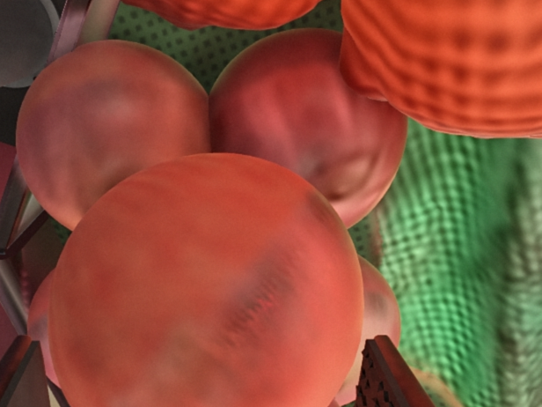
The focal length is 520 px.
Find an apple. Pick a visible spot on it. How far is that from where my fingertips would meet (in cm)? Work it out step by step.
Where the fingertips would meet: pixel (202, 375), depth ≈ 14.0 cm
Apple: pixel (175, 330), depth ≈ 10.2 cm
Forward = object depth - fingertip depth = 10.2 - 14.0 = -3.8 cm
Right of the fingertips ≈ -0.5 cm
Down from the fingertips ≈ -1.7 cm
Straight-line distance = √(forward² + right² + down²) = √((-3.8)² + (-0.5)² + (-1.7)²) = 4.2 cm
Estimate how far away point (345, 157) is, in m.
0.18
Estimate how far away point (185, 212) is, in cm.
10.9
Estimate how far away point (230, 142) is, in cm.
18.5
